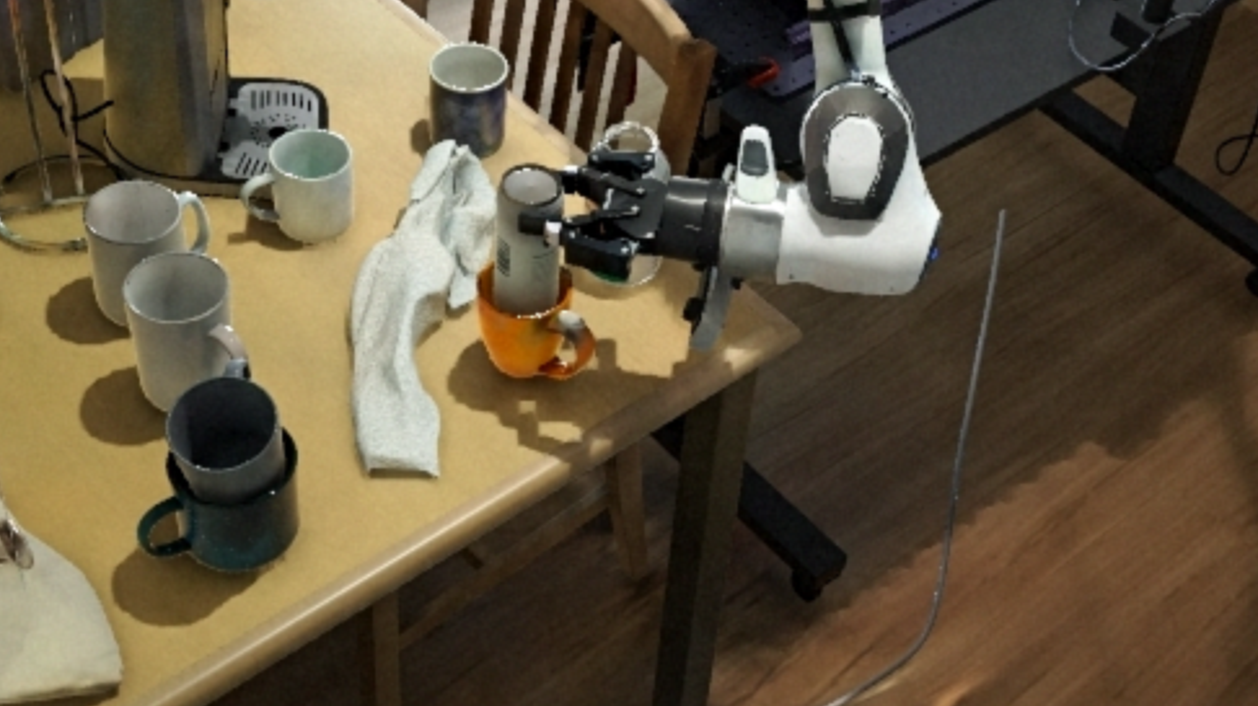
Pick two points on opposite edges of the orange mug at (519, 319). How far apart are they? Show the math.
True size ~ 9.4 cm
Edges: (478, 319), (581, 319)
Apparent size = 581 - 478 = 103 px
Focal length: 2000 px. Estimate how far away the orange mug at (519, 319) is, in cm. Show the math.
Depth = focal length * true size / apparent size = 2000 * 9.4 / 103 = 182.5 cm
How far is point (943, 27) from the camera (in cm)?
230.5
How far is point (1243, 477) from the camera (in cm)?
292.9
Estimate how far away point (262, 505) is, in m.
1.610
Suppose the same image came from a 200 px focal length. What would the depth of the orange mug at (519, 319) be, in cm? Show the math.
Depth = focal length * true size / apparent size = 200 * 9.4 / 103 = 18.3 cm
